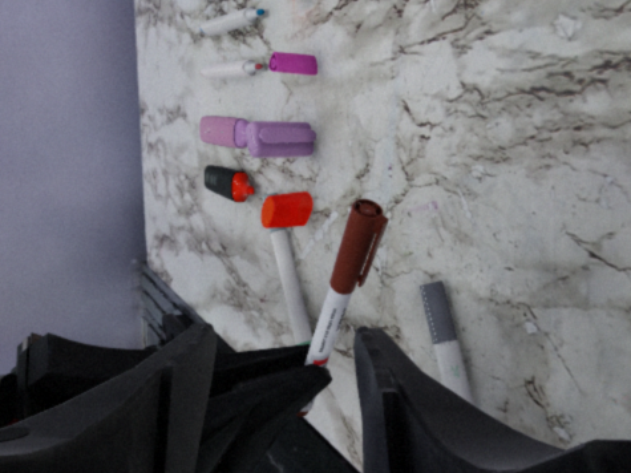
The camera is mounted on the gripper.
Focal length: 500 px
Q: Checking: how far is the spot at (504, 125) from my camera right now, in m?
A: Estimated at 0.220 metres.
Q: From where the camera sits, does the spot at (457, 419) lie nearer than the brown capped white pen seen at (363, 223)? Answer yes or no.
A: Yes.
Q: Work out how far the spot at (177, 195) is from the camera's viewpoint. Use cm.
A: Around 60.2 centimetres.
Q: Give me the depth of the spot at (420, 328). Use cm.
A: The spot at (420, 328) sits about 27.8 centimetres away.
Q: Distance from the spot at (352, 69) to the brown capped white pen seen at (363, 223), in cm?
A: Close to 15.9 centimetres.
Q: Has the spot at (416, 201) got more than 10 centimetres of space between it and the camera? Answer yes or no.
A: Yes.
